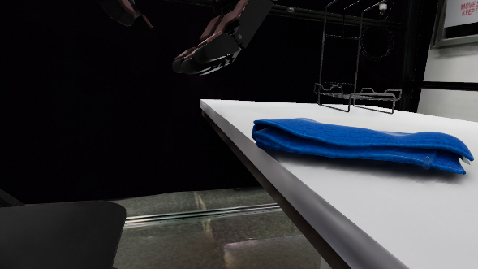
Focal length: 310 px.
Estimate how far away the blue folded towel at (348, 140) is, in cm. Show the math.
True size ~ 15.9 cm
Edges: (252, 128), (472, 156)
Size in pixels = sqrt((472 - 252)**2 + (156 - 128)**2) = 222 px
Distance = focal length * true size / size in pixels = 310 * 15.9 / 222 = 22.2 cm
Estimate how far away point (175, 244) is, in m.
1.254
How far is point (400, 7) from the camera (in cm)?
195.9
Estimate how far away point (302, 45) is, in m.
1.960
